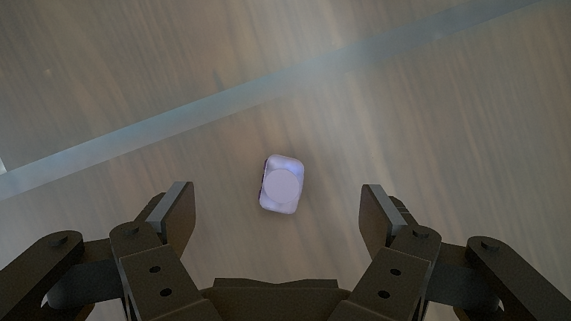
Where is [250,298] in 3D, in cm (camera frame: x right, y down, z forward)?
(-0.8, 3.2, 8.1)

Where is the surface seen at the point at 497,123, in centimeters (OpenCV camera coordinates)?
(14.1, -2.4, 23.4)

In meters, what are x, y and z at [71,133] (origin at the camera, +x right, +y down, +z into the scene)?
(-0.140, -0.018, 0.230)

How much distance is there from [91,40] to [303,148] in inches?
6.06

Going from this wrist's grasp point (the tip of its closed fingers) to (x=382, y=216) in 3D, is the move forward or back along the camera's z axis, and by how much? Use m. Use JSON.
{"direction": "back", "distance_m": 0.033}

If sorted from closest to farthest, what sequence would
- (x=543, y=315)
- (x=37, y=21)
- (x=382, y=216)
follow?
(x=543, y=315), (x=382, y=216), (x=37, y=21)

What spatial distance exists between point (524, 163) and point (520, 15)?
0.097 metres

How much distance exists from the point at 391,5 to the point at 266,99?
10.1cm

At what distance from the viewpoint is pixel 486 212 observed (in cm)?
23.8

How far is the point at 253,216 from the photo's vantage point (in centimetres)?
23.6

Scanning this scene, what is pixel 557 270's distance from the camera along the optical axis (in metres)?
0.242

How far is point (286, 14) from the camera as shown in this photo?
8.92 inches

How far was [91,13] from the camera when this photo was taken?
22.5cm

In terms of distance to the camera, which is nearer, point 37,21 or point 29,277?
point 29,277

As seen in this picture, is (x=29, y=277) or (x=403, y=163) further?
(x=403, y=163)

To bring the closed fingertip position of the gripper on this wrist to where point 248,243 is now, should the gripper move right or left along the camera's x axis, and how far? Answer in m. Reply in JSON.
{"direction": "left", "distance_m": 0.022}

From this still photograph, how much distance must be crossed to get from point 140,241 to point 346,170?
6.22 inches

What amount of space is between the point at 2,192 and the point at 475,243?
0.905 feet

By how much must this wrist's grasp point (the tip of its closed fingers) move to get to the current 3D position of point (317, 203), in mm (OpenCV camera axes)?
(25, 11, 82)

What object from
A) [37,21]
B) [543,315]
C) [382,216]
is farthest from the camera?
[37,21]

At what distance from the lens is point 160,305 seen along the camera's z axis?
0.070 meters

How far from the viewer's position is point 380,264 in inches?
3.32

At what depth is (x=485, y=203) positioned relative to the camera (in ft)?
0.779

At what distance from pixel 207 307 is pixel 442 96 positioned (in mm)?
215

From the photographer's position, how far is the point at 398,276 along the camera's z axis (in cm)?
8.0

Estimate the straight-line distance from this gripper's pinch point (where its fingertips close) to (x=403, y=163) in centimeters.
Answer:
11.6

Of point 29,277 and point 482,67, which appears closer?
point 29,277
